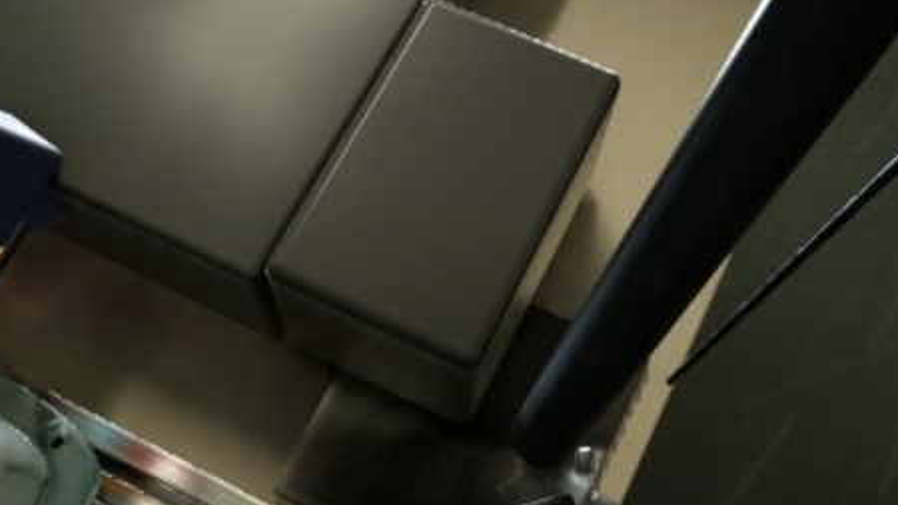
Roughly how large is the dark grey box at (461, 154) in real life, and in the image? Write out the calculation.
True span ≈ 19.3 cm
Endpoints: (353, 373), (522, 34)
Apparent span = √((522 − 353)² + (373 − 34)²) = 379 px
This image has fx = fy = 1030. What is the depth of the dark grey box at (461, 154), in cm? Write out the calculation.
Distance = focal length × true span / apparent span = 1030 × 19.3 / 379 = 52.5 cm
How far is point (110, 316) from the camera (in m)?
0.587
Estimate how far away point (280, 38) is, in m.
0.542
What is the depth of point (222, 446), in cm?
56.4
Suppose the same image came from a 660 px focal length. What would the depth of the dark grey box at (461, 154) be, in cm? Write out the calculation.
Distance = focal length × true span / apparent span = 660 × 19.3 / 379 = 33.6 cm
